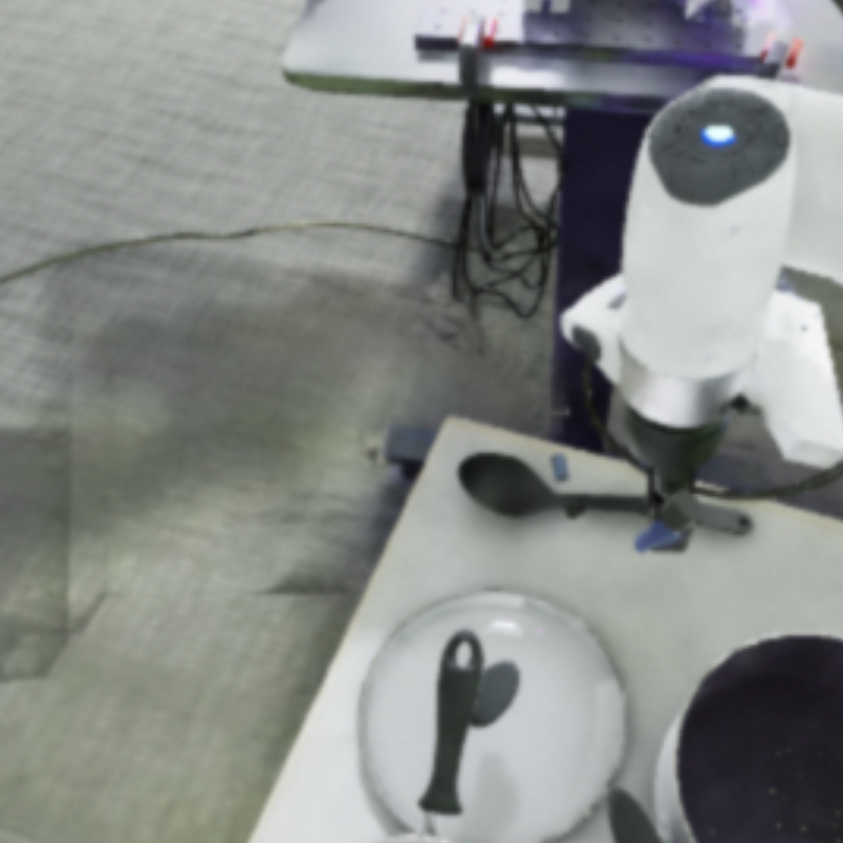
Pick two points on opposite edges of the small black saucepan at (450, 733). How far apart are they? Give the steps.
Physical size ≈ 15.7 cm
Endpoints: (435, 836), (467, 629)
Size in the image = √((467 - 435)² + (836 - 629)²) = 209 px
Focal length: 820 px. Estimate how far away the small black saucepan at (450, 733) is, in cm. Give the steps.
Depth = focal length · physical size / size in the image = 820 · 15.7 / 209 = 61.6 cm
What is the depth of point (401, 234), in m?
1.656
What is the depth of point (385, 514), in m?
1.341
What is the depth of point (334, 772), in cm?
70.1
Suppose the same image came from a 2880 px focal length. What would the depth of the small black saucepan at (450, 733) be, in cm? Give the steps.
Depth = focal length · physical size / size in the image = 2880 · 15.7 / 209 = 216.3 cm
